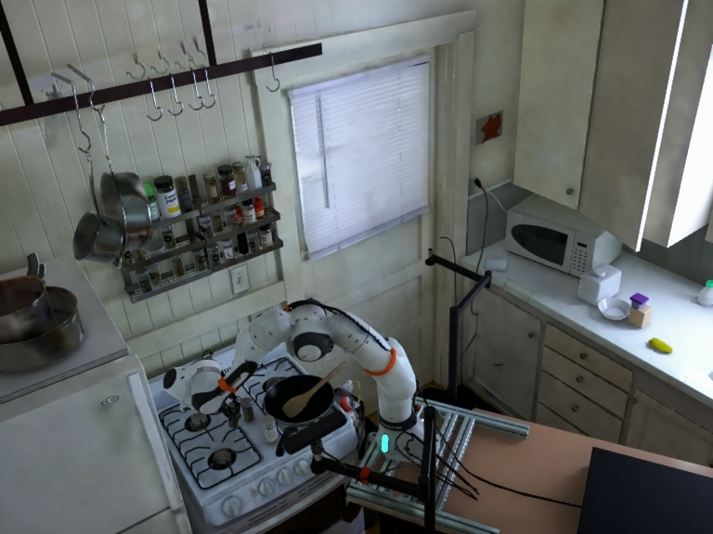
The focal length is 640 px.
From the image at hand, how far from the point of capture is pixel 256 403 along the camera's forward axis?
249.4 cm

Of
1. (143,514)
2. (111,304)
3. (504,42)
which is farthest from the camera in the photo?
(504,42)

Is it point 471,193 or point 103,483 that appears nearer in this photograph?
point 103,483

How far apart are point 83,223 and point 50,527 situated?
0.872 m

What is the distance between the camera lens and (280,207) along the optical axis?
2.555 metres

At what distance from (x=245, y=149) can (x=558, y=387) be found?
6.170 feet

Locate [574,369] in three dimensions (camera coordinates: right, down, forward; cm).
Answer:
(101.1, 47.6, 298.0)

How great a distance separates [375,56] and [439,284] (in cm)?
137.7

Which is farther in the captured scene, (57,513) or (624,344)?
(624,344)

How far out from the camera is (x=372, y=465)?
7.354 ft

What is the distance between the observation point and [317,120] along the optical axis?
2.618 meters

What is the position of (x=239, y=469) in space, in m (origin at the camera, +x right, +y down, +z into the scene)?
(-0.412, 0.712, 2.253)

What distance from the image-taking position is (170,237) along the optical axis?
2300mm

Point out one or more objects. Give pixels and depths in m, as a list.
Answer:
- drawer (602, 366): 2.822 m
- cupboard door (507, 332): 3.276 m
- white yellow spice jar (174, 210): 2.228 m
- large pan (36, 347): 1.560 m

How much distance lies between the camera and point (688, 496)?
6.476ft

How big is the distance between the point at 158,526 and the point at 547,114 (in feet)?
7.572

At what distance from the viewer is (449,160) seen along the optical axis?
9.966ft

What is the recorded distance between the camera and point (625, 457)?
211.5cm
